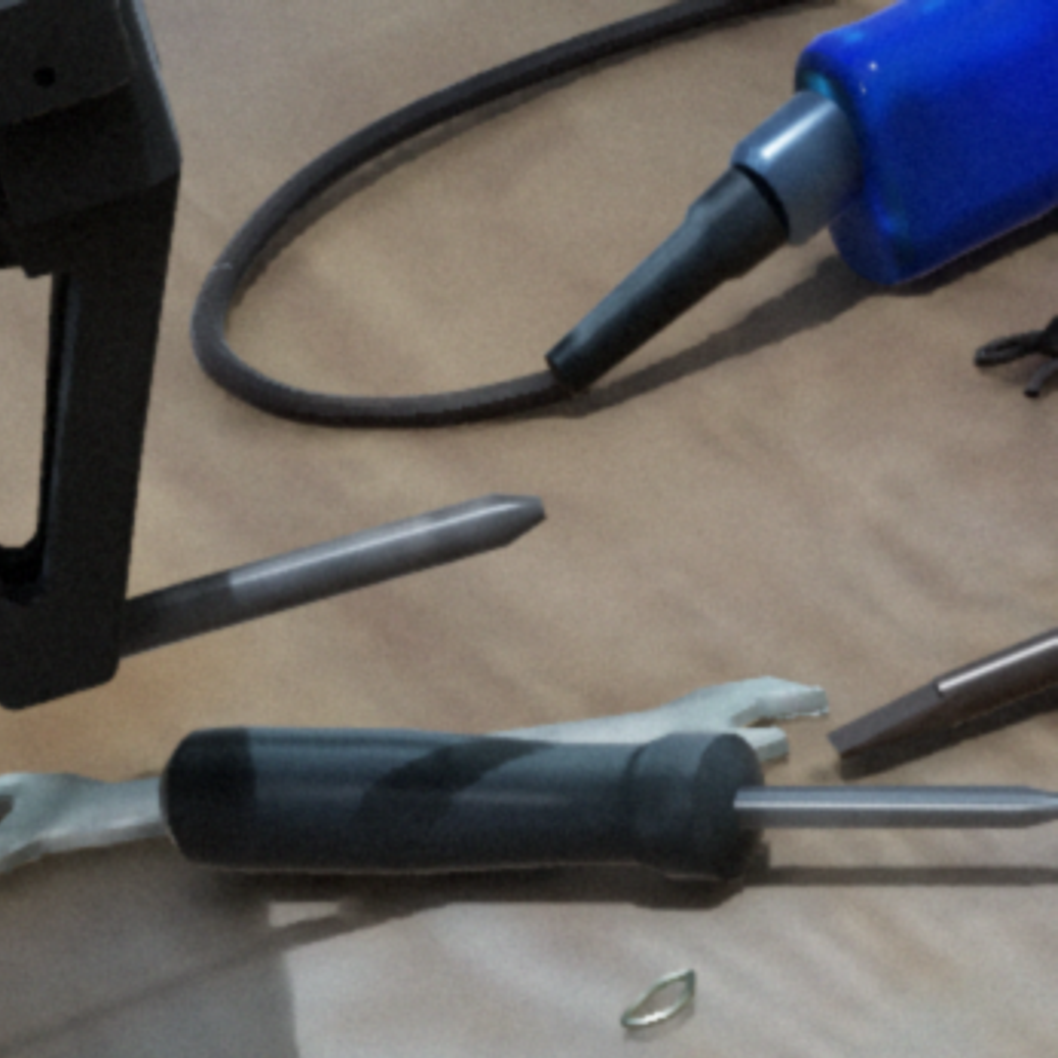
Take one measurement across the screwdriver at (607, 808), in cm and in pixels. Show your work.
Actual size ≈ 1.5 cm
Edge pixels: (607, 864), (609, 743)
Size in pixels = sqrt((609 - 607)^2 + (864 - 743)^2) = 121 px
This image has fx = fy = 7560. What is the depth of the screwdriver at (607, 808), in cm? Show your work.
Depth = focal length * actual size / size in pixels = 7560 * 1.5 / 121 = 93.7 cm
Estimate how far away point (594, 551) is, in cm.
102.2
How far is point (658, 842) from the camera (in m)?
0.913
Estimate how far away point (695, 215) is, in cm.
106.4
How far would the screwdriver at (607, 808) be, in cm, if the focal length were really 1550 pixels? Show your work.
Depth = focal length * actual size / size in pixels = 1550 * 1.5 / 121 = 19.2 cm
